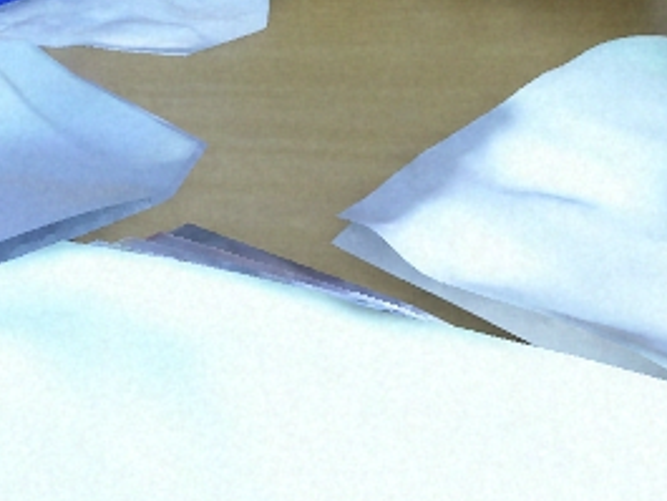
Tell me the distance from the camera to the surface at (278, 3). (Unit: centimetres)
The surface at (278, 3) sits about 36.0 centimeters away.

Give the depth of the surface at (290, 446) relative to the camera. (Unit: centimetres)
Approximately 14.5 centimeters.

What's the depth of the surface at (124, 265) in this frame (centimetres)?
About 18.7 centimeters.

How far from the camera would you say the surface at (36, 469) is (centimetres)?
The depth is 14.6 centimeters.

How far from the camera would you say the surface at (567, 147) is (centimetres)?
Roughly 24.3 centimeters from the viewpoint.

